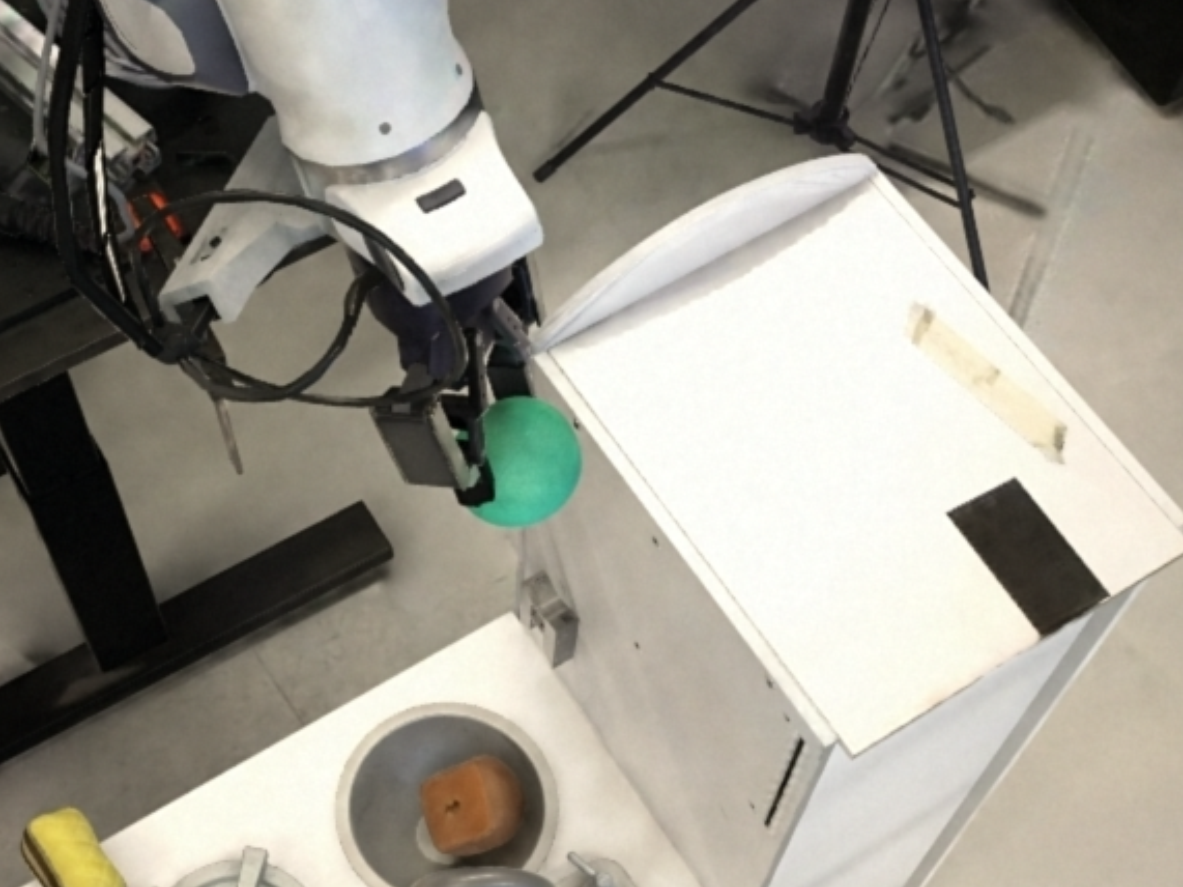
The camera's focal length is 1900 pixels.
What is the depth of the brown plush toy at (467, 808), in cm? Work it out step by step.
True size ≈ 7.7 cm
Edges: (427, 824), (521, 788)
Size in the image = √((521 − 427)² + (824 − 788)²) = 101 px
Depth = focal length × true size / size in the image = 1900 × 7.7 / 101 = 144.9 cm
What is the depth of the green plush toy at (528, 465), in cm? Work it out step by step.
True size ≈ 6.8 cm
Edges: (517, 528), (540, 397)
Size in the image = √((540 − 517)² + (528 − 397)²) = 133 px
Depth = focal length × true size / size in the image = 1900 × 6.8 / 133 = 97.1 cm
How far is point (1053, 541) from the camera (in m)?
1.074
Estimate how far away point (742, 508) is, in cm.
108.4
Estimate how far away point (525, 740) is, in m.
1.424
